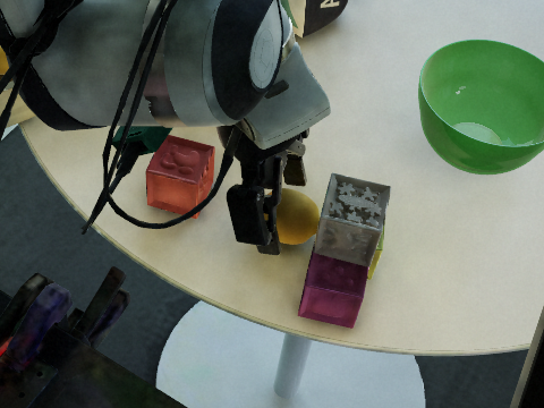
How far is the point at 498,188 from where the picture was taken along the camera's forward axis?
0.940 m

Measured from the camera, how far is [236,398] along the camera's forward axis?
1884mm

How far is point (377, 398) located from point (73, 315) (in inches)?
46.60

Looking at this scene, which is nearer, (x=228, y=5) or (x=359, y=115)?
(x=228, y=5)

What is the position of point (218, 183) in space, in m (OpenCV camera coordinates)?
(-0.043, -0.016, 0.682)

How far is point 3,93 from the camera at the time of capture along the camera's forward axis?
889 millimetres

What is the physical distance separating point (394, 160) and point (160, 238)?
0.272m

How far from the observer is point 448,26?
42.95 inches

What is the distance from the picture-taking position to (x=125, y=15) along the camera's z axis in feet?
1.857

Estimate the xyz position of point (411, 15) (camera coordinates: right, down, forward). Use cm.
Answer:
(17.1, -23.2, 109.8)

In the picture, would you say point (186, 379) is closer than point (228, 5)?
No

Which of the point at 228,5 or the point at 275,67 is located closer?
the point at 228,5

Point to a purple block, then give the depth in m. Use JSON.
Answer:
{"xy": [338, 285], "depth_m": 0.784}

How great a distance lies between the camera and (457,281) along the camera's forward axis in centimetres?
86.2

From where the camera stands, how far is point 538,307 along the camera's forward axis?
0.853 m

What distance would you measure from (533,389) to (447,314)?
0.501 m

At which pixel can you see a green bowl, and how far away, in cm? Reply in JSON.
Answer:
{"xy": [465, 112], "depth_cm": 99.2}

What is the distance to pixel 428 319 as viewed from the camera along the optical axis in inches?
32.79

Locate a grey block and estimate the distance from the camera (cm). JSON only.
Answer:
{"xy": [353, 240], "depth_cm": 77.4}

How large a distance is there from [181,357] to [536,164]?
115.0 cm
